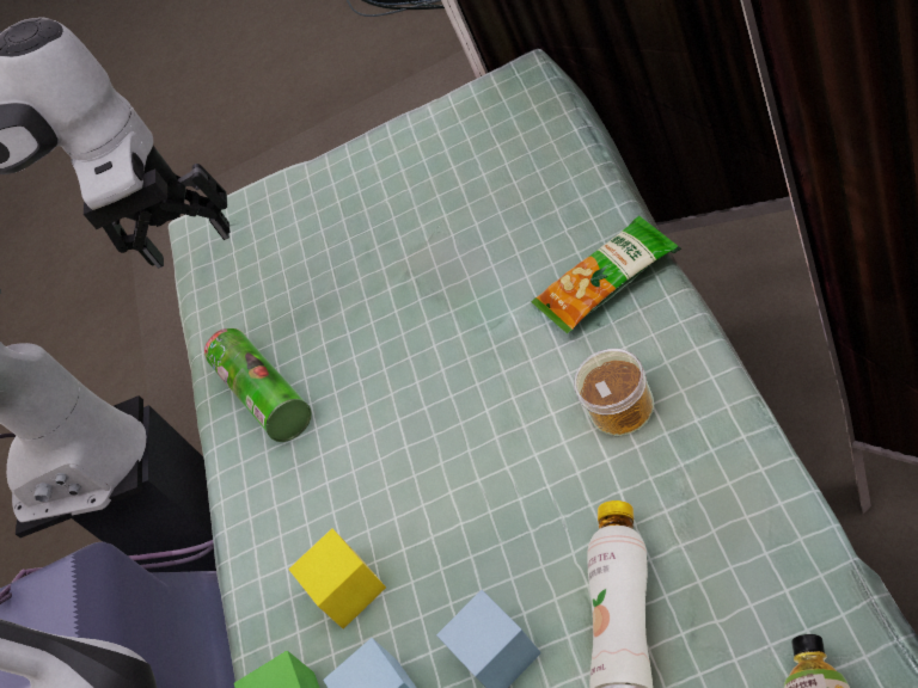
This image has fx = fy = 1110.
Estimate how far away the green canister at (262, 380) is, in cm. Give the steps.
Actual size ≈ 6.4 cm
Edge pixels: (241, 401), (275, 369)
Size in pixels = √((275 − 241)² + (401 − 369)²) = 47 px
Depth = focal length × actual size / size in pixels = 1110 × 6.4 / 47 = 151.1 cm
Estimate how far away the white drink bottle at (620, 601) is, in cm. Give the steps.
Actual size ≈ 5.6 cm
Edge pixels: (591, 601), (645, 601)
Size in pixels = 645 − 591 = 54 px
Depth = focal length × actual size / size in pixels = 1110 × 5.6 / 54 = 115.1 cm
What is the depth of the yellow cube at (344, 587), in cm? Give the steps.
Actual size ≈ 9.7 cm
Edge pixels: (309, 549), (364, 608)
Size in pixels = √((364 − 309)² + (608 − 549)²) = 81 px
Depth = focal length × actual size / size in pixels = 1110 × 9.7 / 81 = 132.9 cm
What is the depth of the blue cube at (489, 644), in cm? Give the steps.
Actual size ≈ 9.6 cm
Edge pixels: (457, 612), (519, 674)
Size in pixels = √((519 − 457)² + (674 − 612)²) = 88 px
Depth = focal length × actual size / size in pixels = 1110 × 9.6 / 88 = 121.1 cm
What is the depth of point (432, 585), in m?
1.322
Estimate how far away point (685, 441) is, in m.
1.312
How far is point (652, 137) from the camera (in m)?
2.014
